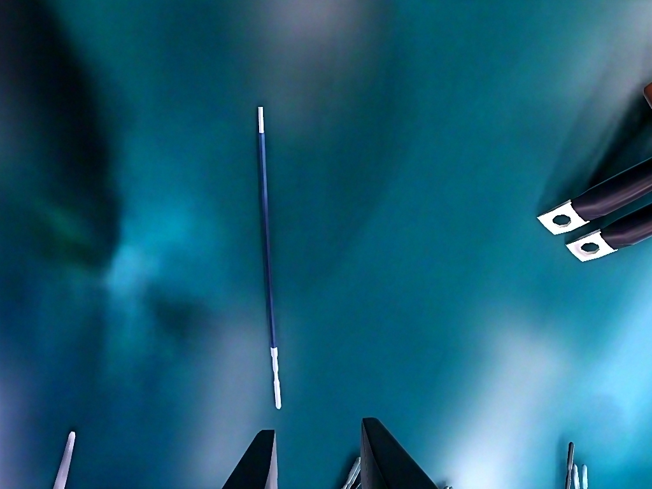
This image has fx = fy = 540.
From where the picture was taken, the connector at (623, 186) is about 13.5cm away.
distance from the dark blue wire at (265, 226) to the connector at (623, 186) is roughly 9.3cm
Measured from the camera, point (274, 179) is 14.4cm away.
In the real scene, point (82, 430) and point (423, 442) are separated by 11.3cm, point to point.
